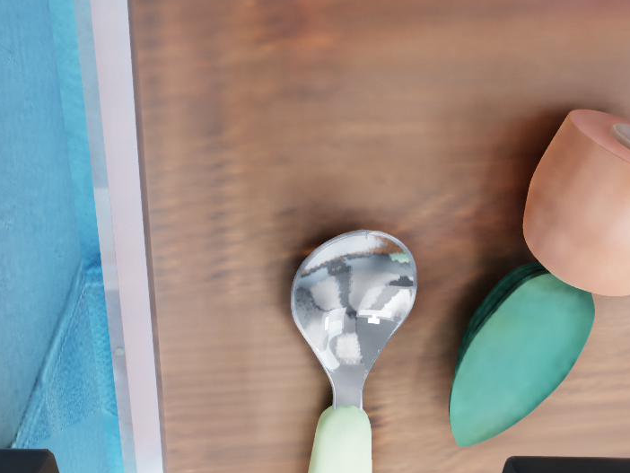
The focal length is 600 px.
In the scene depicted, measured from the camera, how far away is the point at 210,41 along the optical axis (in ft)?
0.441

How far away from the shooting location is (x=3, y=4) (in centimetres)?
29.8

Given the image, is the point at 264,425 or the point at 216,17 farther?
the point at 264,425

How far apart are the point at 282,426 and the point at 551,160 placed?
0.338ft

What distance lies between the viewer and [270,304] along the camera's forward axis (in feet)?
0.529

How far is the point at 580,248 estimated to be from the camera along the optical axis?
0.135 metres

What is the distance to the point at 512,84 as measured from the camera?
0.150 m

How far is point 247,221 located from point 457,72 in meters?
0.063

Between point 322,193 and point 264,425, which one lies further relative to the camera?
point 264,425

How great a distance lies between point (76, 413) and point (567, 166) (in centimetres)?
37.9

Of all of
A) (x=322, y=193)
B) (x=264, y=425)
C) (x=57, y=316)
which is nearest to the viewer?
(x=322, y=193)

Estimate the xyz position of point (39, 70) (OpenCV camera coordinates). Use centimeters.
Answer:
(-16.1, -9.7, 34.1)

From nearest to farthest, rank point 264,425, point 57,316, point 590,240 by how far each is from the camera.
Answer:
point 590,240 → point 264,425 → point 57,316

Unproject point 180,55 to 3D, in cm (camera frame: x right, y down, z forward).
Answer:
(-3.1, -4.1, 13.4)

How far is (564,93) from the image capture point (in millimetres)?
153

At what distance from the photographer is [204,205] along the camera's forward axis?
148 mm

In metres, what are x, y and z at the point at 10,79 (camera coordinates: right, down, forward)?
(-0.161, -0.083, 0.308)

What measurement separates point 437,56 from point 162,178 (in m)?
0.072

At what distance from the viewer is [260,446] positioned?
178mm

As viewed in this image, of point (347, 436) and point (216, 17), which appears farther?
point (347, 436)

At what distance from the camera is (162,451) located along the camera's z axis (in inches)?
6.88

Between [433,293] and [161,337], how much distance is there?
75 mm

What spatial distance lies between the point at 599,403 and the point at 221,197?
0.439 feet
